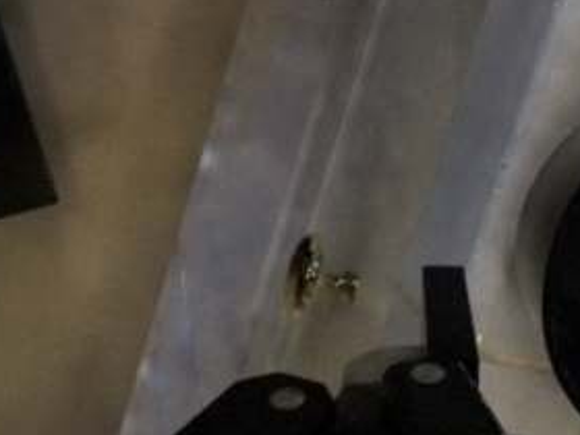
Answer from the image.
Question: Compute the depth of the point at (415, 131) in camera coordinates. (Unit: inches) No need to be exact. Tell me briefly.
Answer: 13 inches.

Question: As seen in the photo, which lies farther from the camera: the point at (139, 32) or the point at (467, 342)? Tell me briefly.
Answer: The point at (139, 32) is more distant.

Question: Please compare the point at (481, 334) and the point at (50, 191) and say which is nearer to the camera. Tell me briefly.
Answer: The point at (481, 334).

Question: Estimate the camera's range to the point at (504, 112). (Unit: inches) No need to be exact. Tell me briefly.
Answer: Maybe 9 inches.

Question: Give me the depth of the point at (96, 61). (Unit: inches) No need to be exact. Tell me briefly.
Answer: Estimated at 43 inches.

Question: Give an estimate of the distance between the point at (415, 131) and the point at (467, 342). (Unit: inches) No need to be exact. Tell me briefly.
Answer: I get 7 inches.

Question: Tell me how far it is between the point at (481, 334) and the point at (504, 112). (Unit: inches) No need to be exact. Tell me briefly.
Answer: Close to 2 inches.

